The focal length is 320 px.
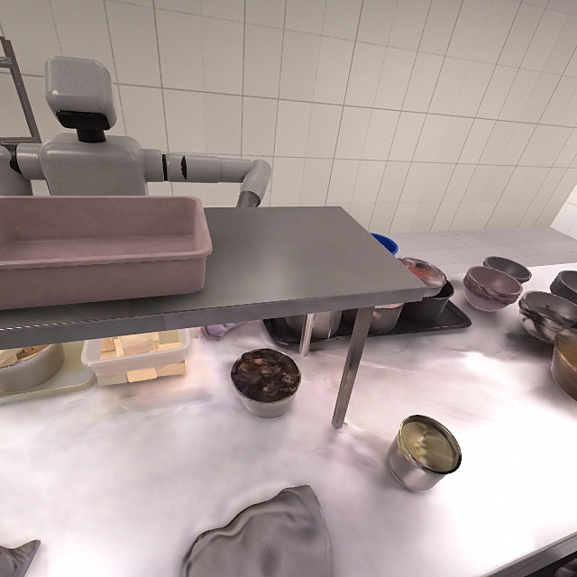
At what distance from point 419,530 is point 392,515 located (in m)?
0.06

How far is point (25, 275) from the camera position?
1.133 feet

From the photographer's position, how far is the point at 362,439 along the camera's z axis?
786mm

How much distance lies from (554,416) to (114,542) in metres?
1.11

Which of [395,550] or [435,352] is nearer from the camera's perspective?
[395,550]

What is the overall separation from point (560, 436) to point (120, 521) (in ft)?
3.50

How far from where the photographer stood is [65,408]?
765 mm

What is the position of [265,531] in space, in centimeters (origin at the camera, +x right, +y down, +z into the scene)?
(-4.0, 42.8, 56.7)

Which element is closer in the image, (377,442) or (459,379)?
(377,442)

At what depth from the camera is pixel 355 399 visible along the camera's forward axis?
878 millimetres

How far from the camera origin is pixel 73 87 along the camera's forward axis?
78.6 centimetres

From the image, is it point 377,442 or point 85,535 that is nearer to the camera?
point 85,535

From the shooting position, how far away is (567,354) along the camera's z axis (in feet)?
3.15

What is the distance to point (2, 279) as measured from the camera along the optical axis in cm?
34.0

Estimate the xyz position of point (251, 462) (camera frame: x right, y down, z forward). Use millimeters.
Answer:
(-83, 385, 714)

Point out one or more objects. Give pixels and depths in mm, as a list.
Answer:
- pink tray (128,250): 499 mm
- large steel bowl (27,369): 720 mm
- black tray (448,317): 1222 mm
- steel container (416,475): 664 mm
- clear plastic tub (101,370): 779 mm

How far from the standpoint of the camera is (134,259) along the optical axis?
36.3 cm

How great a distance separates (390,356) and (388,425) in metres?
0.25
